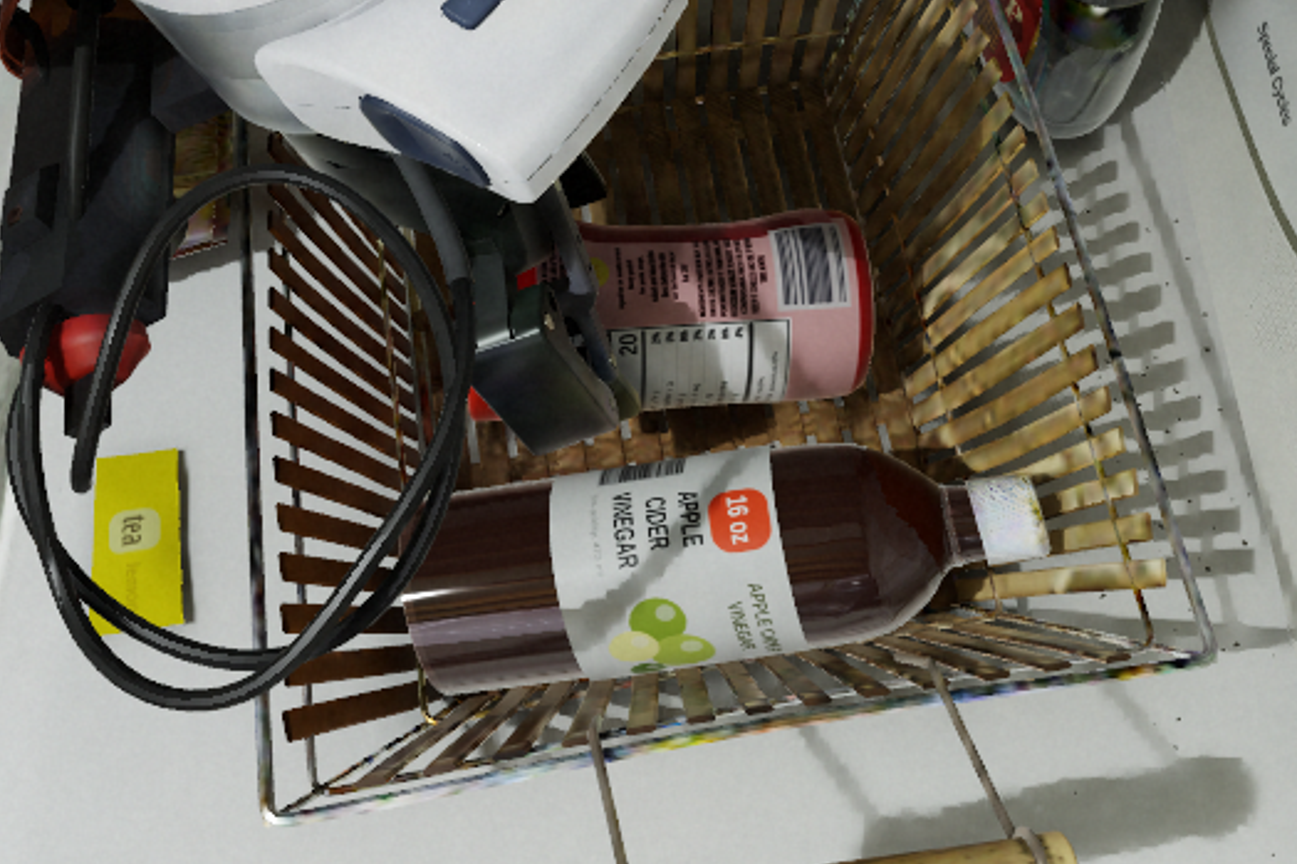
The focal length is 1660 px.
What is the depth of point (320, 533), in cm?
47.2
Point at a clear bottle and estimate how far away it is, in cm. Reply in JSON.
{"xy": [1082, 30], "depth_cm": 60.4}
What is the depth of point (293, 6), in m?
0.35
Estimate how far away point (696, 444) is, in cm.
57.2
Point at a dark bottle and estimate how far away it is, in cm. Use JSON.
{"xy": [523, 612], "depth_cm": 48.0}
